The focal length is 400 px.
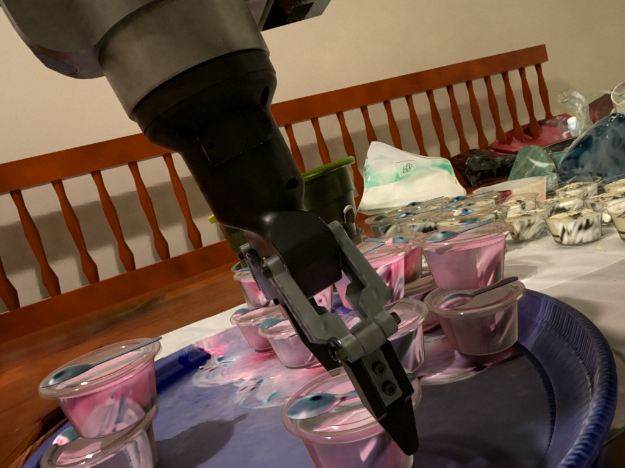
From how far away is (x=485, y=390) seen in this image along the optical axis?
0.906ft

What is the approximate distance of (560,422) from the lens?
8.65 inches

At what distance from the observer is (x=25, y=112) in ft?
4.193

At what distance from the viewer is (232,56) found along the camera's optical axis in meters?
0.165

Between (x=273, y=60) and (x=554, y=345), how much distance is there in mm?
1527

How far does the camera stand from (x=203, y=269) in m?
1.349

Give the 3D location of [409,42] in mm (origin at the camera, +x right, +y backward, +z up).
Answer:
(434, -1794, 862)

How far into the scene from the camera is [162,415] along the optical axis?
391 millimetres

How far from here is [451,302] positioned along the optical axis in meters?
0.315

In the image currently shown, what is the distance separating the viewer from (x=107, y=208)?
1244mm

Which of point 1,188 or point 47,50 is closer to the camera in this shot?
point 47,50

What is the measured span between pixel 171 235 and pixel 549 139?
1701 millimetres

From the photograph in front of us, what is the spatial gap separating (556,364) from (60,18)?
1.109ft

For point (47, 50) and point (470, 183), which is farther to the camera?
point (470, 183)

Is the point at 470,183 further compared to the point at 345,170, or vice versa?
the point at 470,183

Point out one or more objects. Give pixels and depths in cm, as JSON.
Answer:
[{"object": "dessert cup", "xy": [569, 224], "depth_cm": 52.1}, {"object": "pink jelly cup", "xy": [126, 382], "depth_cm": 26.8}]

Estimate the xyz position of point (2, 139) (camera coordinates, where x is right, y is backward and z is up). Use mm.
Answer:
(-976, -1257, 299)

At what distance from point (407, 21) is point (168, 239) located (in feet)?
4.585
